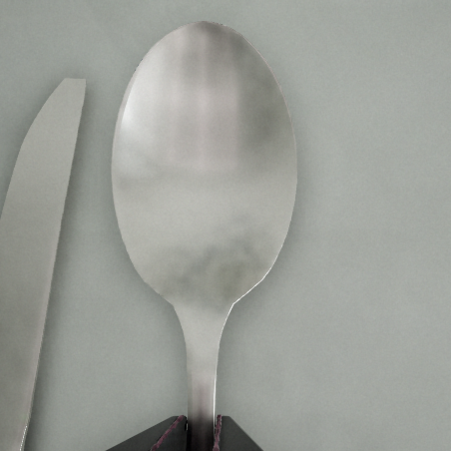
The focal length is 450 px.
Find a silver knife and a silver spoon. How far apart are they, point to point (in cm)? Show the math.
Silver knife: pixel (45, 160), depth ≈ 13.7 cm
Silver spoon: pixel (167, 159), depth ≈ 11.2 cm
Offset in the image plane ≈ 4.2 cm
Depth offset = 13.7 - 11.2 = 2.5 cm
Distance = sqrt(offset in the image plane^2 + depth offset^2) = sqrt(4.2^2 + 2.5^2) = 4.9 cm
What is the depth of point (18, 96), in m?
0.148
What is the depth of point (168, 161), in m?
0.112
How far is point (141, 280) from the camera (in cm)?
13.0
